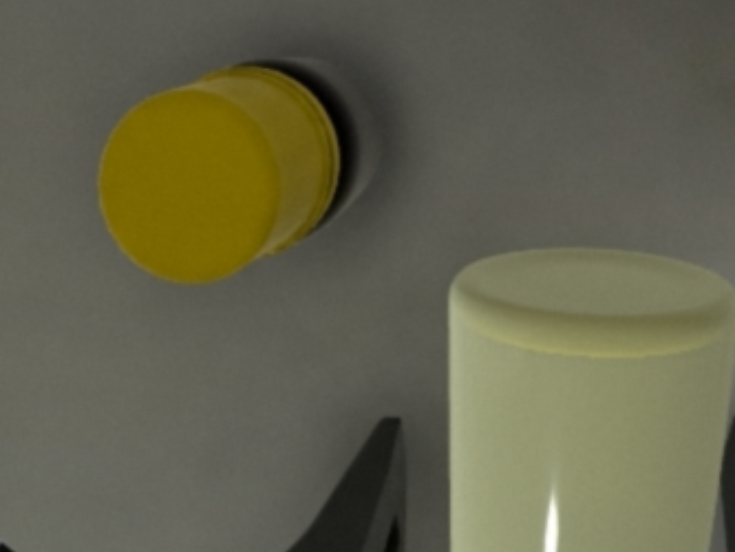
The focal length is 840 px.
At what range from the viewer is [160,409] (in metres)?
0.148

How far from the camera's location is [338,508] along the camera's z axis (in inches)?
3.99

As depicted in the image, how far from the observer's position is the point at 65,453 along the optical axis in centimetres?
15.4

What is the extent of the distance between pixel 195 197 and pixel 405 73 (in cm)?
5.8

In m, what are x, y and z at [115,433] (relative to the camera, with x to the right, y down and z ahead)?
(-0.048, 0.029, 0.151)

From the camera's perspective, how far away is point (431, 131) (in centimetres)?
12.9

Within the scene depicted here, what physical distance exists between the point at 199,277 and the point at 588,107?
0.234 feet

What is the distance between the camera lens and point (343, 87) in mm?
111

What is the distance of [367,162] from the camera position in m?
0.115

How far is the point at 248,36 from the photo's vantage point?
0.424 ft

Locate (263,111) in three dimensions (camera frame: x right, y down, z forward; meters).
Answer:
(-0.010, -0.016, 0.082)

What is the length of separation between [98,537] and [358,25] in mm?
110

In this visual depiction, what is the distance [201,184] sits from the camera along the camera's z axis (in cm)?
7.9
